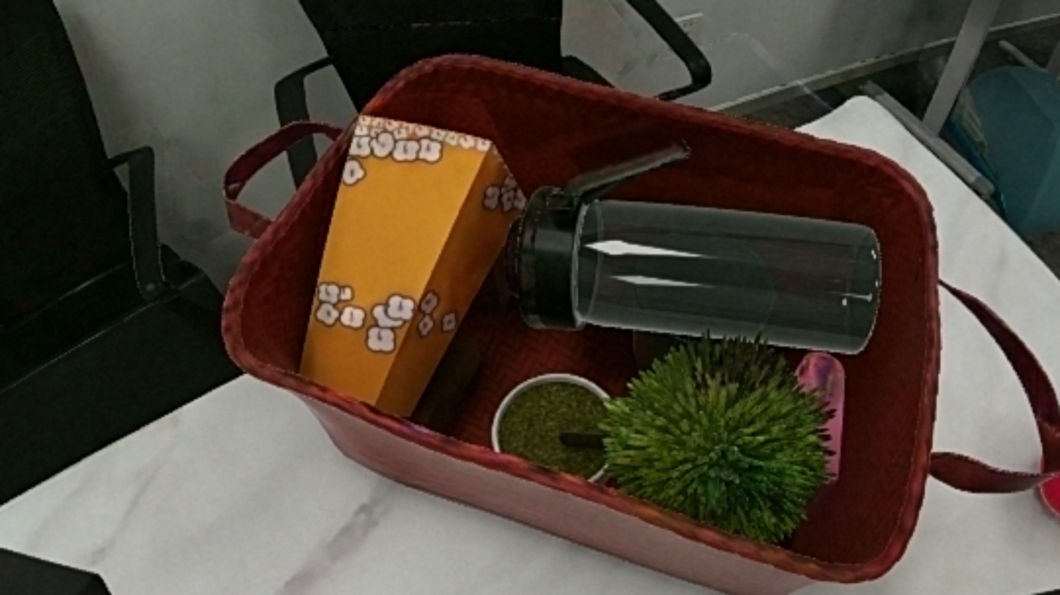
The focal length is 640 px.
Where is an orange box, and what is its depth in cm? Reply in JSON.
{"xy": [385, 337], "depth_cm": 37.2}
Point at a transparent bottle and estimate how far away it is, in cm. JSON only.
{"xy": [776, 294], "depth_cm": 31.4}
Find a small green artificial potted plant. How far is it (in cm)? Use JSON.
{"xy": [706, 464], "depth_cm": 25.7}
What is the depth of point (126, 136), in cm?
95.5
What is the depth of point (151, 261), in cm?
70.3
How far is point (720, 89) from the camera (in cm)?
156.6
